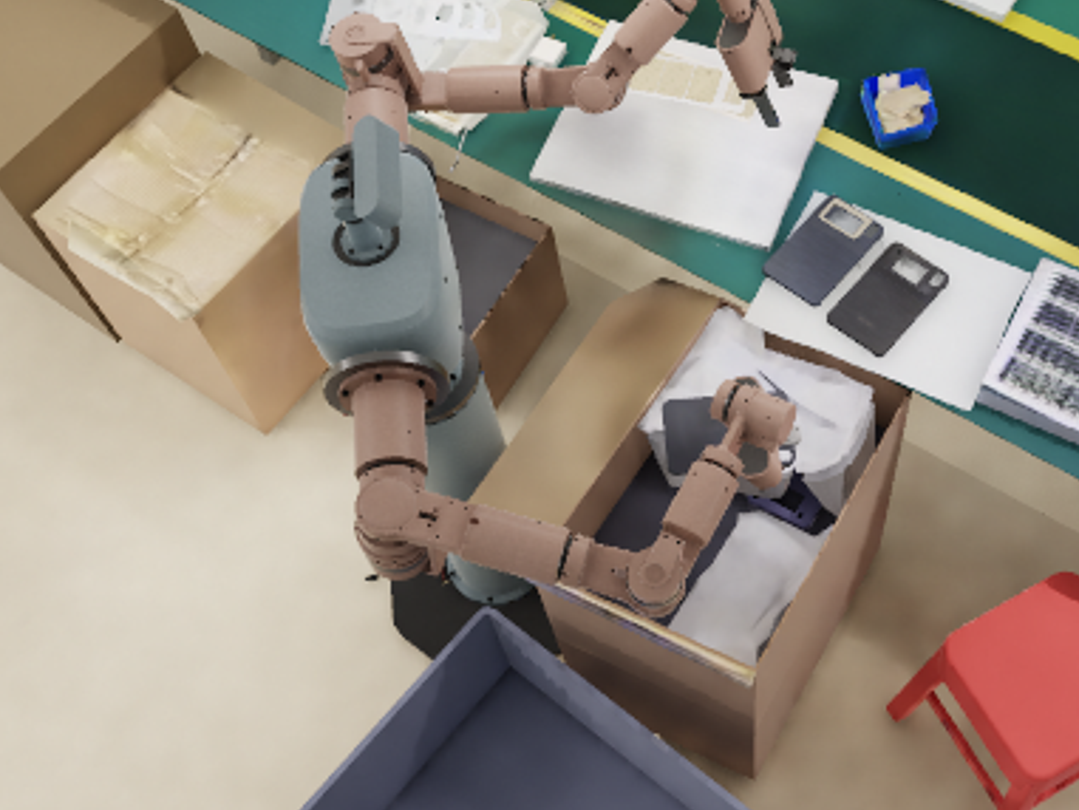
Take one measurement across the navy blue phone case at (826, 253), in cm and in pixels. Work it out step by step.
True size ≈ 12.3 cm
Opposite edges: (798, 228), (849, 274)
Apparent size = sqrt((849 - 798)^2 + (274 - 228)^2) = 69 px
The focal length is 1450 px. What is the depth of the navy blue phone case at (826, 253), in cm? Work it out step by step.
Distance from the camera = focal length * true size / apparent size = 1450 * 12.3 / 69 = 258.5 cm
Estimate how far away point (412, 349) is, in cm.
194.3
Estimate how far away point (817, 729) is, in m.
2.843
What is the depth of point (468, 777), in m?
2.548
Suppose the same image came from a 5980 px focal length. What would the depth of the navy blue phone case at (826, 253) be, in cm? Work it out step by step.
Distance from the camera = focal length * true size / apparent size = 5980 * 12.3 / 69 = 1066.0 cm
